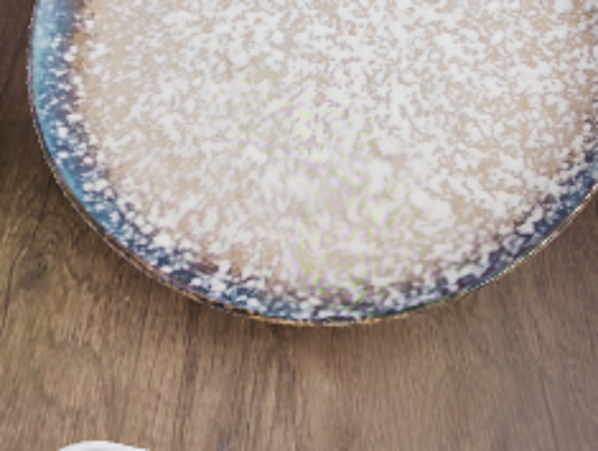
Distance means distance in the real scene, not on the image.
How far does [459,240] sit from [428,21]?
10.4cm

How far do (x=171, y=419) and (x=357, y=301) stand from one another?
9.4 centimetres

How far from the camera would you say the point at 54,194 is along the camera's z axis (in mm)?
402

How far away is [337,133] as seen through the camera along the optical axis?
354 mm

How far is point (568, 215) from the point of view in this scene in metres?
0.318

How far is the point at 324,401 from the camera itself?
352 millimetres

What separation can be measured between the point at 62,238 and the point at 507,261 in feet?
0.677

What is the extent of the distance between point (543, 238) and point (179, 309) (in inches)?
6.38

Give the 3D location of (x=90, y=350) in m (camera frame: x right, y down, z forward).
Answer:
(-0.090, 0.053, 0.366)

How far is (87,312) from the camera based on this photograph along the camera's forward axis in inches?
14.73

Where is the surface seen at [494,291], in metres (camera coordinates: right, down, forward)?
(0.089, 0.029, 0.372)

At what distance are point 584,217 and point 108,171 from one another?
22.2 cm

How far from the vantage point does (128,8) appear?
38.1cm

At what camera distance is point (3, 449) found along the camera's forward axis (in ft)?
1.142

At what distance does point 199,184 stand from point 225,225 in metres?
0.022

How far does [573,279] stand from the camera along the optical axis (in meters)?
0.373

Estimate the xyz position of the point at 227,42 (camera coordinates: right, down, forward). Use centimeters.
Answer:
(-3.3, -8.5, 37.2)

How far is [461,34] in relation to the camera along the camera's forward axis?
0.361 metres
